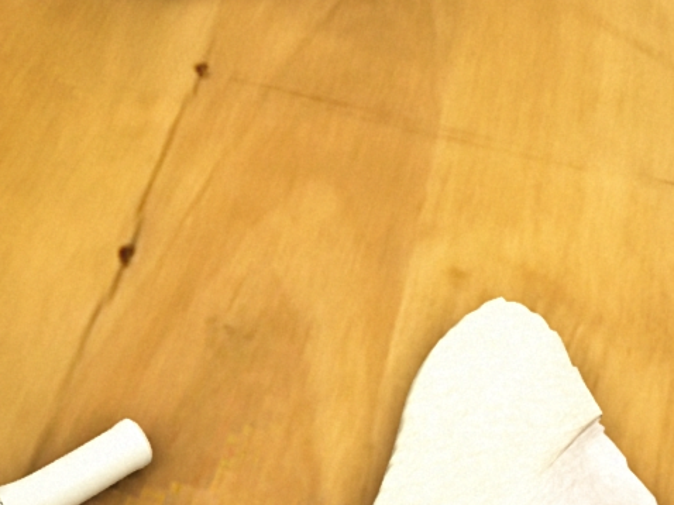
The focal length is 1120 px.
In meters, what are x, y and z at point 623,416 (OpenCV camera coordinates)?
(0.074, 0.042, 0.290)

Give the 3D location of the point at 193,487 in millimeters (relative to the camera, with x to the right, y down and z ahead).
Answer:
(-34, 55, 269)

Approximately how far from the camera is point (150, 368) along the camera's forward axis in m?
0.284

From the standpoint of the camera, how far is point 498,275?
0.308 meters

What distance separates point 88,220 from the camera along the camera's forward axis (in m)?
0.305

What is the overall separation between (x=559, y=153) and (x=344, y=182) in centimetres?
6.7

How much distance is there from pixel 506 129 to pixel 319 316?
88 mm

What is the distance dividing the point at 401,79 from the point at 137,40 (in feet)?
0.269

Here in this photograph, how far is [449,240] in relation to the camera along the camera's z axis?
0.313 m

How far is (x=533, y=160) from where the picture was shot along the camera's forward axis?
1.086ft

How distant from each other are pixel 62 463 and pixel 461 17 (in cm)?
19.0

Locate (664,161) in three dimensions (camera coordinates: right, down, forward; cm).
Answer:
(10.0, -2.8, 33.6)

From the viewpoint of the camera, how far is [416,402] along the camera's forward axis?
0.269 m

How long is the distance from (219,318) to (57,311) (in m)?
0.041

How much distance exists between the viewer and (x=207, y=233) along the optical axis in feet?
1.005

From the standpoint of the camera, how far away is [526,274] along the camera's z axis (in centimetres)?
31.0

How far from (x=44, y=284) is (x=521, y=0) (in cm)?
18.1

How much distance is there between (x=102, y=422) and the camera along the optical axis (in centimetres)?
27.5
